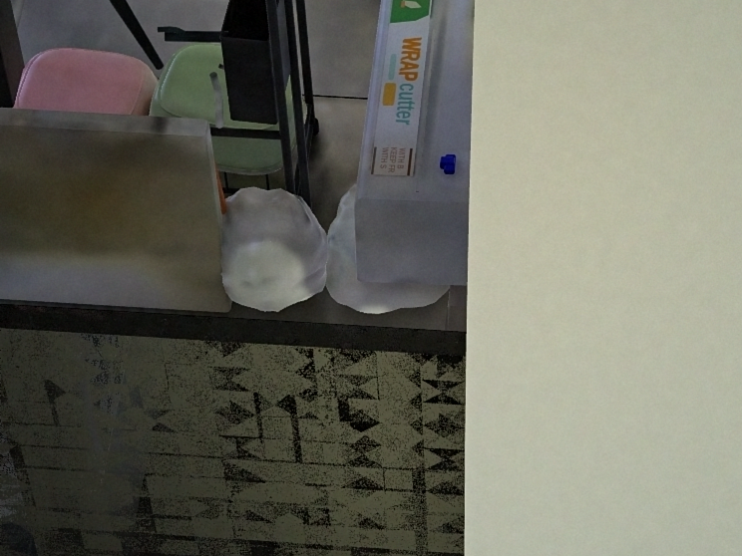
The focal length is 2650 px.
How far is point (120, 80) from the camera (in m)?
2.518
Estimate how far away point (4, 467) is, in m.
3.171
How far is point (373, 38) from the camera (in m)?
2.693
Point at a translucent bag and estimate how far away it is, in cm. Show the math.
Position in the image: (262, 263)
Opposite edges: (221, 248), (328, 251)
Apparent size = sqrt((328 - 221)^2 + (251 - 248)^2) = 107 px
Real size ≈ 9.8 cm
Distance from the camera = focal length * real size / apparent size = 2650 * 9.8 / 107 = 242.7 cm
